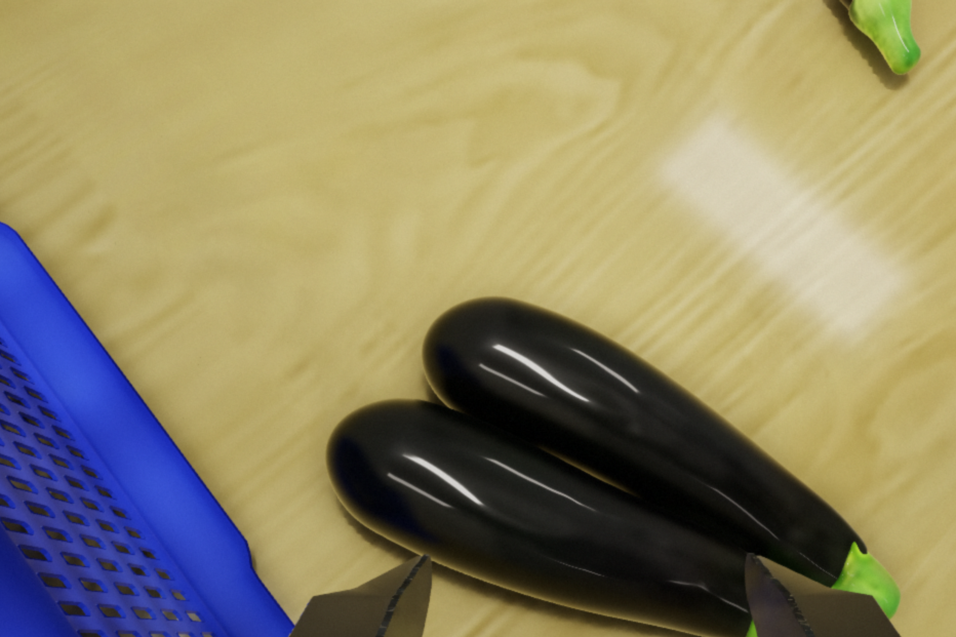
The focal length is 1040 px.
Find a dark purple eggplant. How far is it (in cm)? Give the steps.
Location: (520, 534)
Opposite edges: (524, 594), (578, 468)
Span in the image = √((578 - 524)² + (594 - 468)²) = 137 px
Physical span ≈ 3.9 cm
Distance from the camera = focal length × physical span / span in the image = 1040 × 3.9 / 137 = 29.6 cm
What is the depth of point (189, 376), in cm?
32.3
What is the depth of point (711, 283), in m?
0.371
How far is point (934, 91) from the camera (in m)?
0.427
